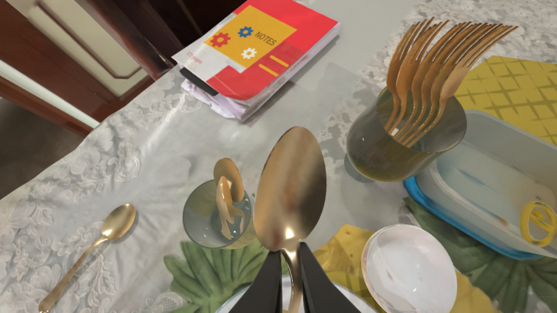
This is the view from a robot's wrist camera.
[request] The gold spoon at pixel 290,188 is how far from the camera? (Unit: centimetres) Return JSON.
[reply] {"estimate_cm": 9.1}
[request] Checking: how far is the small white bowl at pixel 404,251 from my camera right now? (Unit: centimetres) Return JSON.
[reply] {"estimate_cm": 27.3}
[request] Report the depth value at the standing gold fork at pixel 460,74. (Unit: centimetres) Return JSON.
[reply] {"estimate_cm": 18.0}
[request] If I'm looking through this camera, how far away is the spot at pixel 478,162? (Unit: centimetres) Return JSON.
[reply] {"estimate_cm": 29.8}
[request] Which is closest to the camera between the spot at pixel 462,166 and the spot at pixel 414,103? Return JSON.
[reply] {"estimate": "spot at pixel 414,103"}
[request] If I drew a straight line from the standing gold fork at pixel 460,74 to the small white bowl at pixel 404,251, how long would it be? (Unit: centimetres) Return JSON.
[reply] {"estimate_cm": 21.4}
